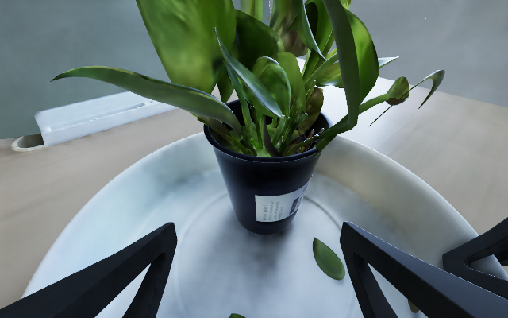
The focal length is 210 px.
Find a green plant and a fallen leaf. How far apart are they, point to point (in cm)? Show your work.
Green plant: pixel (253, 141), depth ≈ 15.9 cm
Fallen leaf: pixel (327, 258), depth ≈ 17.3 cm
Difference across the image ≈ 11.5 cm
Depth difference = 17.3 − 15.9 = 1.4 cm
Total distance = √(difference across the image² + depth difference²) = √(11.5² + 1.4²) = 11.6 cm
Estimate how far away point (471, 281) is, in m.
0.127
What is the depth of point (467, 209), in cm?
21.9
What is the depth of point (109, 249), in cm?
17.0
